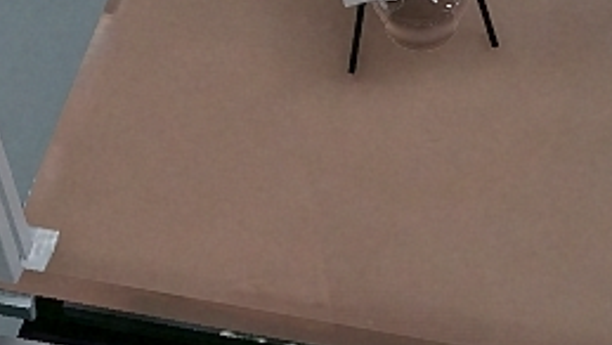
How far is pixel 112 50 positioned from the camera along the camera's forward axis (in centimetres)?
163.8

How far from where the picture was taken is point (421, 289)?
148.2cm

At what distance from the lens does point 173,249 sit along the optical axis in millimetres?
1518

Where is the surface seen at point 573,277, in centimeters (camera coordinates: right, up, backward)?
(19.1, -7.5, -148.0)

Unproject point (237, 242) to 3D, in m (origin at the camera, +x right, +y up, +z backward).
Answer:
(-0.050, -0.051, -1.519)

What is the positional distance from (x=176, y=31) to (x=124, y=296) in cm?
25.6

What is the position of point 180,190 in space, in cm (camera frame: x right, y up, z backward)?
(-9.4, -1.3, -155.1)

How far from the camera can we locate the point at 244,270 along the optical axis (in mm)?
1502

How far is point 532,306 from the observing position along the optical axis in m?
1.467

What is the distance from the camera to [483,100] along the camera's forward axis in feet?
5.190

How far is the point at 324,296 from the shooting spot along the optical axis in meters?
1.482

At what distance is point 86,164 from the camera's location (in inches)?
61.89

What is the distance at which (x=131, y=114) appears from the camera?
1.598m

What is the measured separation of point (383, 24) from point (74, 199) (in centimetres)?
28.3
